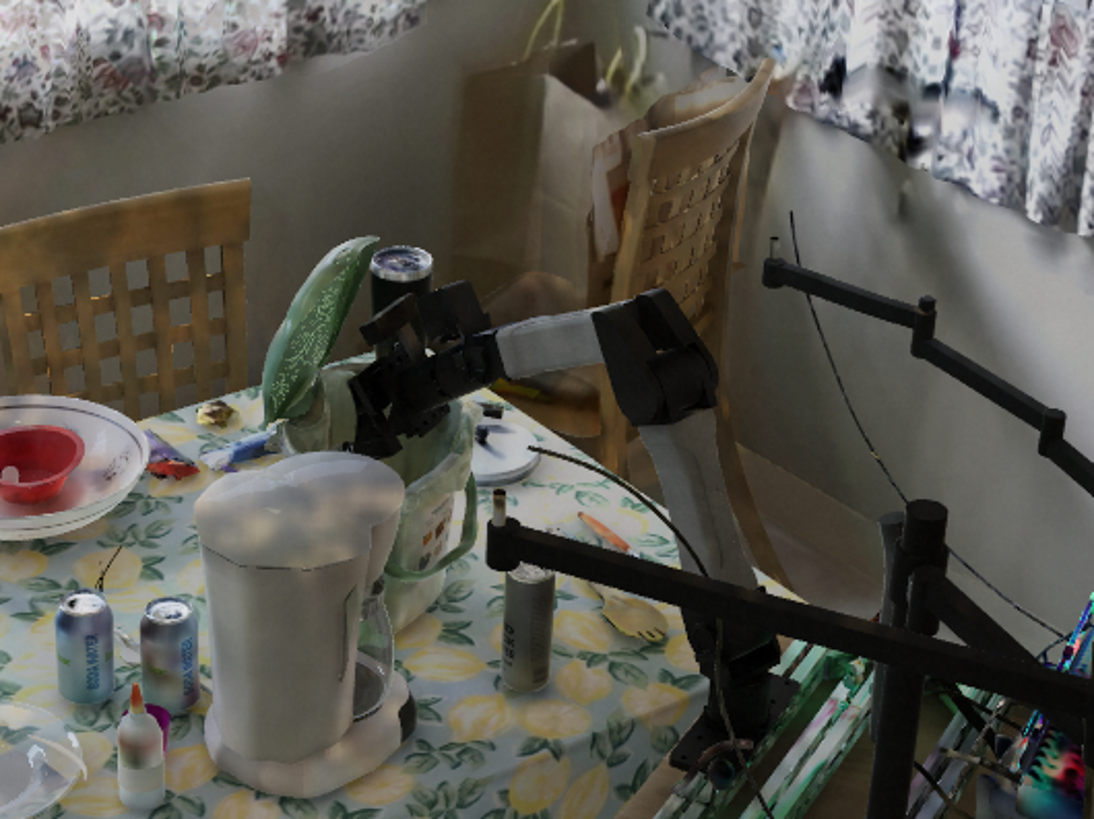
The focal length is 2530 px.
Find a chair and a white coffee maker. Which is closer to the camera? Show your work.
Chair: pixel (211, 225), depth: about 366.1 cm
White coffee maker: pixel (337, 531), depth: about 259.2 cm
Depths: 259.2 < 366.1
Answer: white coffee maker
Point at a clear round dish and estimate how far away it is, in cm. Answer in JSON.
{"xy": [19, 743], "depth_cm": 277.6}
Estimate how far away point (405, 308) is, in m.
2.881
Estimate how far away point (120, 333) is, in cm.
364.9
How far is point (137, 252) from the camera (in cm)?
363.5
